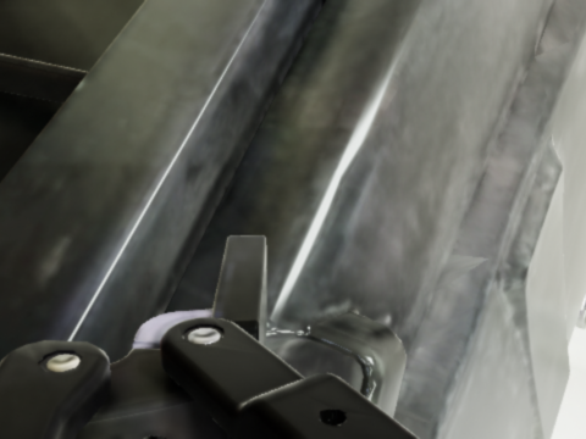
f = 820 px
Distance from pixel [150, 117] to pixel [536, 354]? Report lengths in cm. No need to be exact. 23 cm
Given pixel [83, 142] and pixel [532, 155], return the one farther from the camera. Pixel [532, 155]
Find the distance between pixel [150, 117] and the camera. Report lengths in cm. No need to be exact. 20 cm
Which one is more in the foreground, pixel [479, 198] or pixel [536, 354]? Pixel [479, 198]
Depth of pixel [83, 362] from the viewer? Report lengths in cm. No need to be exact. 11 cm
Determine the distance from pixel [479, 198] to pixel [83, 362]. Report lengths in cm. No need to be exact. 19 cm
